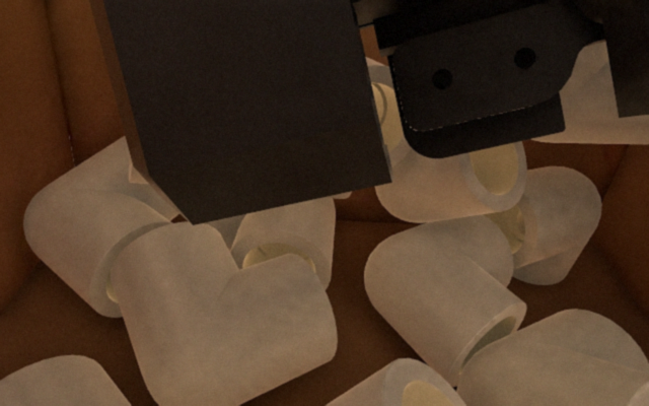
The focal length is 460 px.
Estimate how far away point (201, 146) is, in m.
0.07
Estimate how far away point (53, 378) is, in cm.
9.4
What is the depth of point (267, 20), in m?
0.06
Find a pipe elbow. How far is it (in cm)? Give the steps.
Pixel: (217, 326)
Edge pixels: (130, 339), (317, 276)
Apparent size = sqrt((317 - 130)^2 + (339 - 276)^2) = 197 px
Actual size: about 4.9 cm
Distance = focal length * actual size / apparent size = 460 * 4.9 / 197 = 11.4 cm
